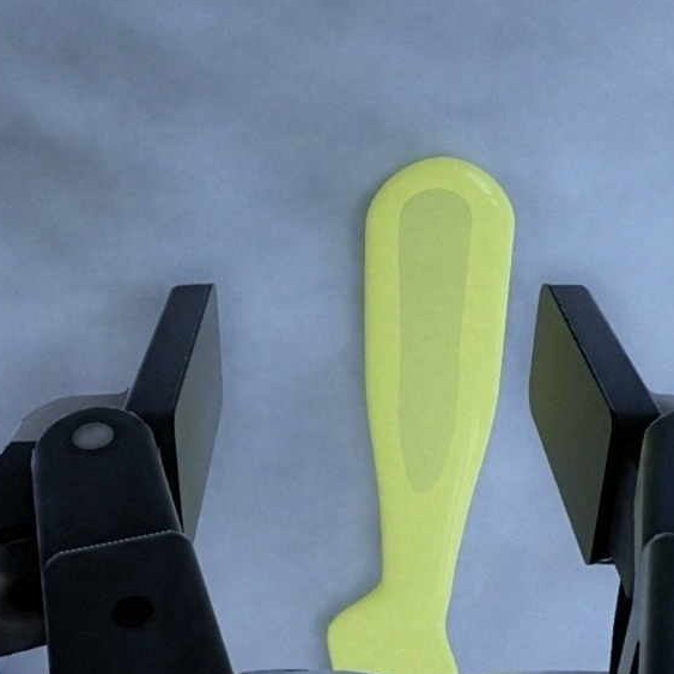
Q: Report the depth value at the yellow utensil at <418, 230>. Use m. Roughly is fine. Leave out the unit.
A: 0.14
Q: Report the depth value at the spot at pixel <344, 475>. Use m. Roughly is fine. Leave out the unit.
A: 0.17
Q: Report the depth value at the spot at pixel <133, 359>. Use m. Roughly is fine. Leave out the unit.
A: 0.16
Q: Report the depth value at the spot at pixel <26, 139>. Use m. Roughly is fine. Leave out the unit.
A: 0.14
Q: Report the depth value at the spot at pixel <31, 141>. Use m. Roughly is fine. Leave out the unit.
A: 0.14
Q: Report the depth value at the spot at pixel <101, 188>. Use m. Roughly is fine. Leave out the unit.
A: 0.14
